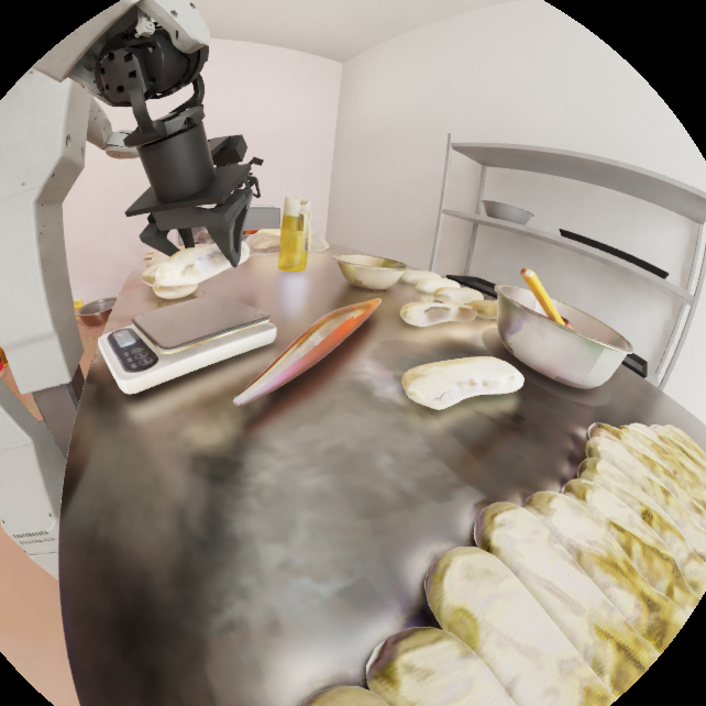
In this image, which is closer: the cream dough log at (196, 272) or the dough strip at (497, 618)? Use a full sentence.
Of the cream dough log at (196, 272) and the dough strip at (497, 618), the camera is closer to the dough strip.
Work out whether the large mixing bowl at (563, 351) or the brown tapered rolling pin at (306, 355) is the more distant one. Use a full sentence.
Of the large mixing bowl at (563, 351) and the brown tapered rolling pin at (306, 355), the one sitting further away is the large mixing bowl.
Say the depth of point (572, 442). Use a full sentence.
Measured from the camera, point (572, 442) is 8.6 inches away.
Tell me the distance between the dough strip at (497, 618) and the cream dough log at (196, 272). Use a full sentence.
As the crow flies, the dough strip at (497, 618) to the cream dough log at (196, 272) is 11.6 inches.
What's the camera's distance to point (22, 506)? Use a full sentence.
In camera coordinates, point (22, 506) has a depth of 12.6 inches.
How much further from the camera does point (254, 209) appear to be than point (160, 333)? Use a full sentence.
The additional distance from the camera to point (254, 209), beyond point (160, 333), is 54.2 inches.
